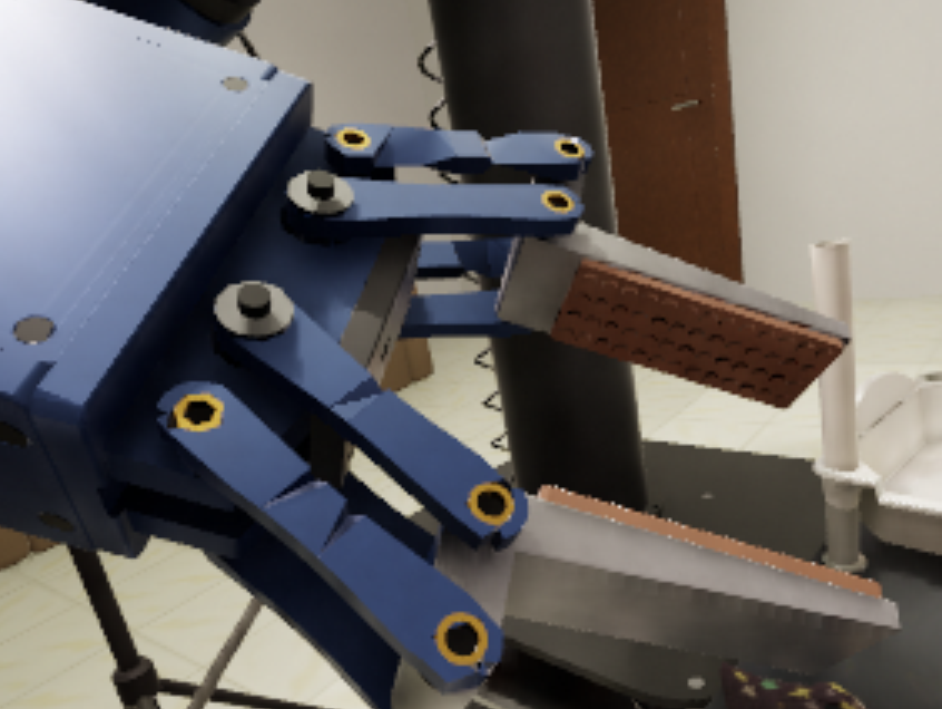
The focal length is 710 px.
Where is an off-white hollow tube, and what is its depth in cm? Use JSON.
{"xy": [823, 279], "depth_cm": 52.8}
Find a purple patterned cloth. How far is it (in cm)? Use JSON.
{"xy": [800, 703], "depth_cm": 44.9}
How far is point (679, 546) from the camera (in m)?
0.10
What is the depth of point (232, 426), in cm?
8.9
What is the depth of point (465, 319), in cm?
14.7
